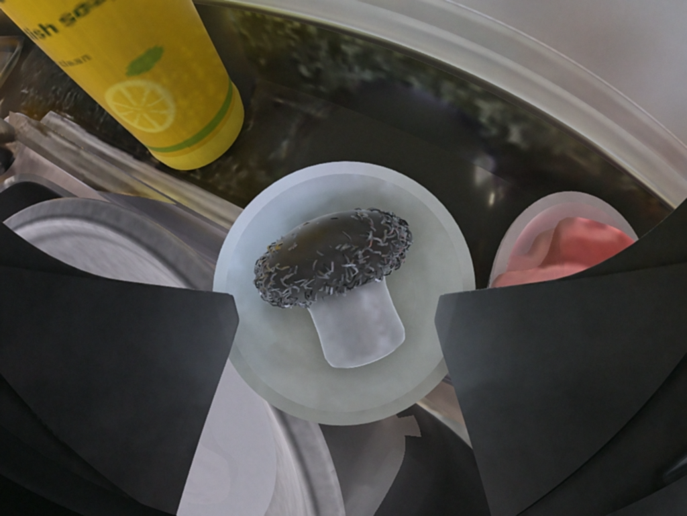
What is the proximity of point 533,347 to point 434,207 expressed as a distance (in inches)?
3.25

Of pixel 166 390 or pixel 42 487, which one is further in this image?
pixel 166 390

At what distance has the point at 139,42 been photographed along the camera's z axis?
0.087 meters

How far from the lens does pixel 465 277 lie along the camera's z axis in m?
0.123

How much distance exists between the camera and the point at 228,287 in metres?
0.125

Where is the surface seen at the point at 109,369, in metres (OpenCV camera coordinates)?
(-0.038, 0.018, 0.046)

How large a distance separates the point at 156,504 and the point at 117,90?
0.129 meters

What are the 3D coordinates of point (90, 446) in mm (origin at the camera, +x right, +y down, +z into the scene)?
(-38, 29, 38)

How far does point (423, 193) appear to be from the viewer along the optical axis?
0.423 feet

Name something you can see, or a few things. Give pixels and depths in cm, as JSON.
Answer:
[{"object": "scrubber", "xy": [355, 242], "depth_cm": 11.0}]

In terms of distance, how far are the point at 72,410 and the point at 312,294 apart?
8.8cm

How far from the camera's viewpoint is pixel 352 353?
0.123 metres

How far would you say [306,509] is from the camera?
138 millimetres

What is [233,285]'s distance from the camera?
12.9cm

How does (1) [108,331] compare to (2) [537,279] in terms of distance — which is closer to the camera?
(1) [108,331]

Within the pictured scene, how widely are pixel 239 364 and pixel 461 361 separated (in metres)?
0.076

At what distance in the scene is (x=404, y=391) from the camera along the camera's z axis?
0.119 m

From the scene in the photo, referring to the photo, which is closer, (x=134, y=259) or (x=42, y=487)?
(x=42, y=487)
